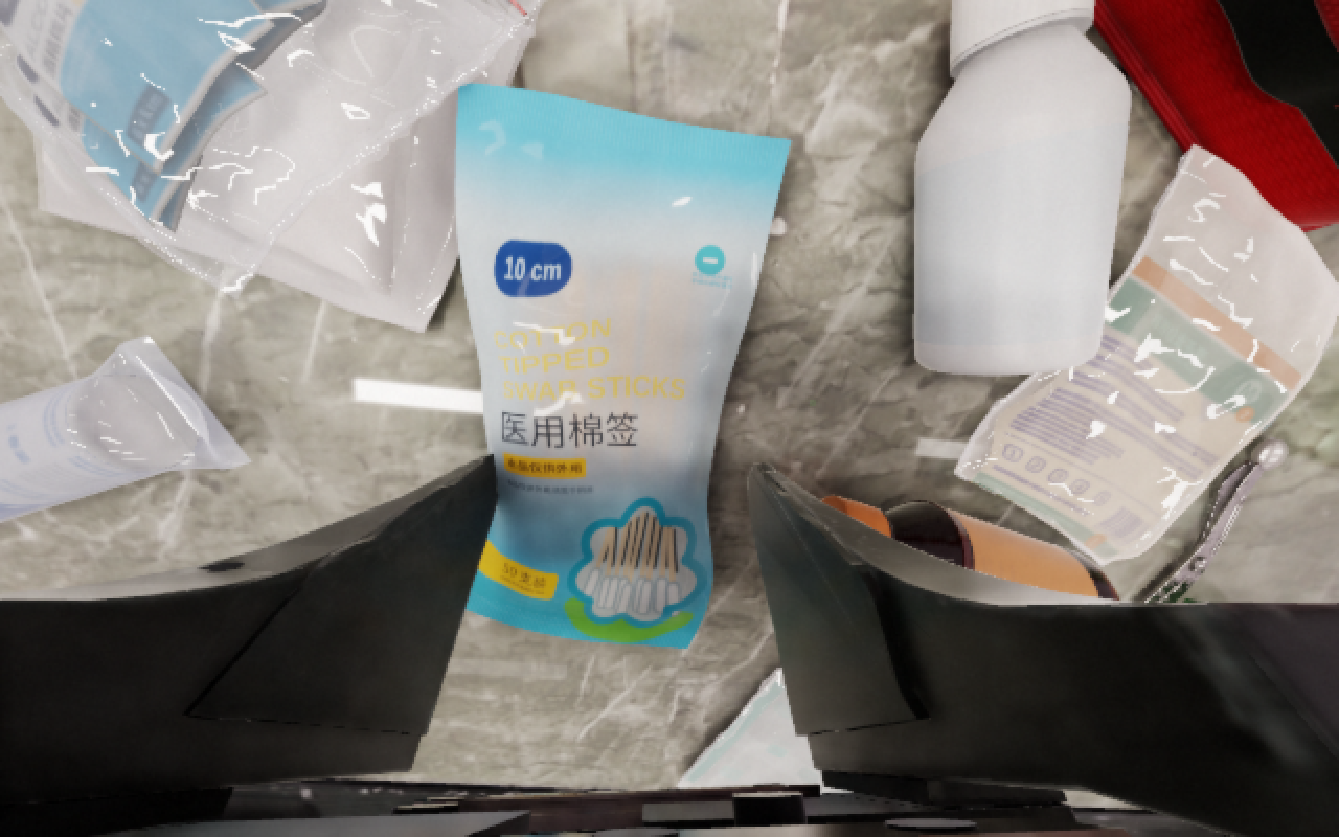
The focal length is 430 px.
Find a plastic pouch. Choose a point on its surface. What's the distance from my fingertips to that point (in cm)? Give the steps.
Where the fingertips would meet: pixel (621, 452), depth: about 13.6 cm
Plastic pouch: pixel (607, 344), depth: about 12.5 cm
Ahead = object depth - fingertip depth = 12.5 - 13.6 = -1.1 cm
Right of the fingertips: about -0.3 cm
Down from the fingertips: about -3.2 cm
Distance = sqrt(ahead^2 + right^2 + down^2) = sqrt((-1.1)^2 + (-0.3)^2 + (-3.2)^2) = 3.4 cm
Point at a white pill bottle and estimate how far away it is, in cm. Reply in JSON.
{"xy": [1040, 166], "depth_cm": 9.9}
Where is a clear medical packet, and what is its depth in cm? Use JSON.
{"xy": [1214, 371], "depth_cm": 14.3}
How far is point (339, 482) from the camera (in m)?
0.157
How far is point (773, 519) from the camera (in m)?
0.119
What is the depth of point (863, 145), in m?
0.134
